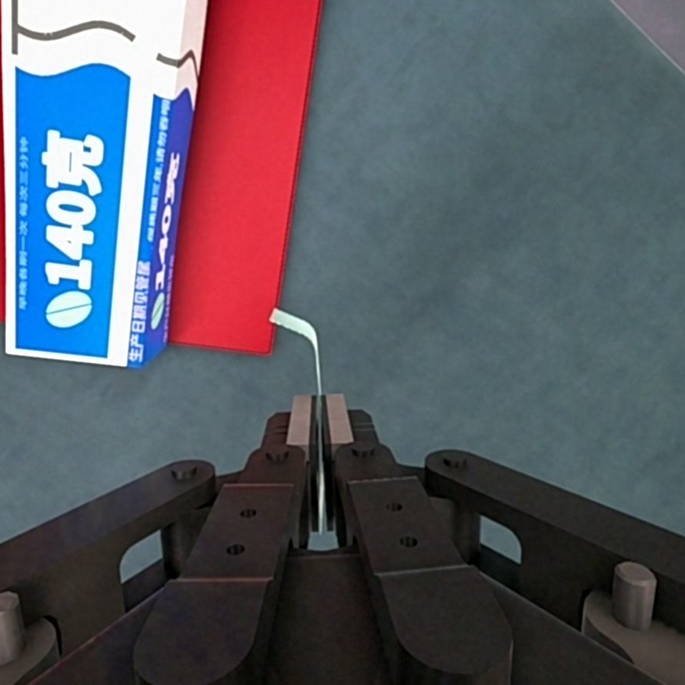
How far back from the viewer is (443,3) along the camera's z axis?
0.713ft

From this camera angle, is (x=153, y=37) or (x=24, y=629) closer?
(x=24, y=629)

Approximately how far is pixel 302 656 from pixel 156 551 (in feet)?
0.779

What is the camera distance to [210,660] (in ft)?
0.171

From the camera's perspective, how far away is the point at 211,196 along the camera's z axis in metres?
0.227

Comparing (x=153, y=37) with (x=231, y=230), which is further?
(x=231, y=230)

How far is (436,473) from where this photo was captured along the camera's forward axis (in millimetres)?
104

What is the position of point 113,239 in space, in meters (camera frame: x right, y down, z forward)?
(-0.085, -0.038, 0.194)

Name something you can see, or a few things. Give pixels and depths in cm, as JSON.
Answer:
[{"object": "red certificate", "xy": [221, 279], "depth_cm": 23.5}, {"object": "pale strip", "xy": [303, 325], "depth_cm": 15.2}]

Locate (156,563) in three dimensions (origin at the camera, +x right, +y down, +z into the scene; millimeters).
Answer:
(-38, 45, 109)

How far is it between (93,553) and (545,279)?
0.220 metres

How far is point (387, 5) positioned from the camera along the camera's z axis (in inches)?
8.52

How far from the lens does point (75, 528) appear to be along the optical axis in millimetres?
87

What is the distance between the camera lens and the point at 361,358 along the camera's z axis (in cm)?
25.2

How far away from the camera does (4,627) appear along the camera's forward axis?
0.070 metres

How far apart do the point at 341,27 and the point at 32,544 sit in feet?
0.710

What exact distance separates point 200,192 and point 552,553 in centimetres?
19.5

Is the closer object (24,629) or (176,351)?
(24,629)
